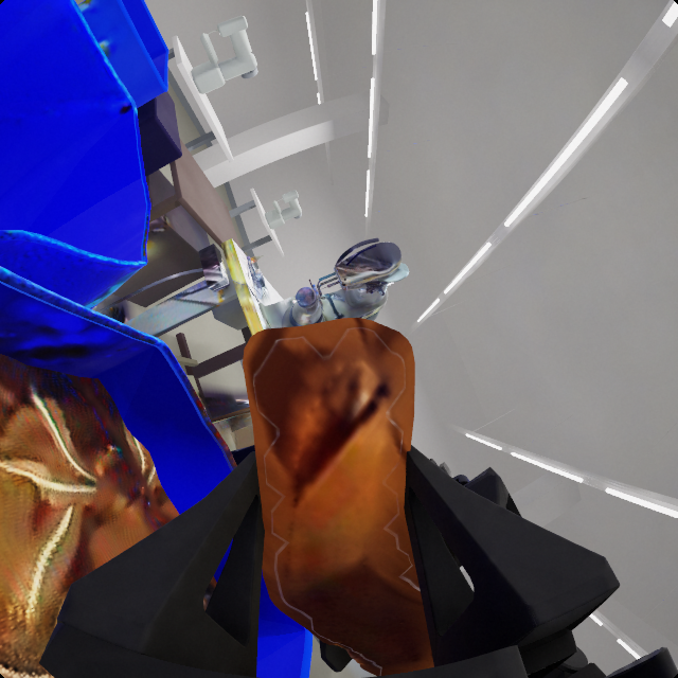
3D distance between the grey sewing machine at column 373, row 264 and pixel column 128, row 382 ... 26.2 in
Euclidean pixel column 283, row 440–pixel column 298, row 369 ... 0.8 in
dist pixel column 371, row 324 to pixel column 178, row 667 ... 3.3 in
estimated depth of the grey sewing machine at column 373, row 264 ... 34.0 in
